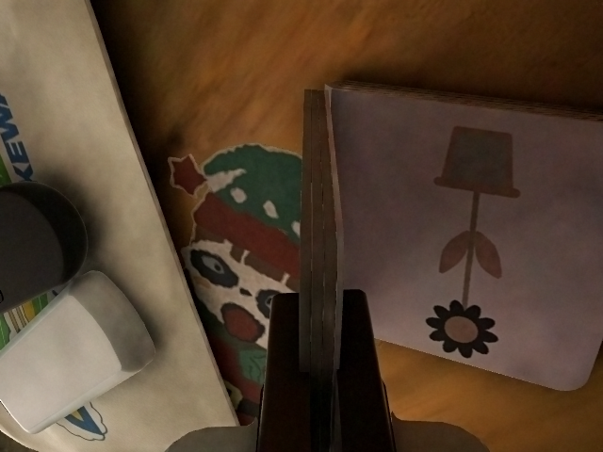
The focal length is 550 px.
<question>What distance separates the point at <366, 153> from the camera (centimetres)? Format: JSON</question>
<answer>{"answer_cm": 13.2}</answer>
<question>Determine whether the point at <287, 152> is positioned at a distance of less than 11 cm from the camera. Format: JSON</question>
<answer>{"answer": false}</answer>
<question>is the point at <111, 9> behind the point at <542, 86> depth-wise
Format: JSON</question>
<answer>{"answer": true}</answer>
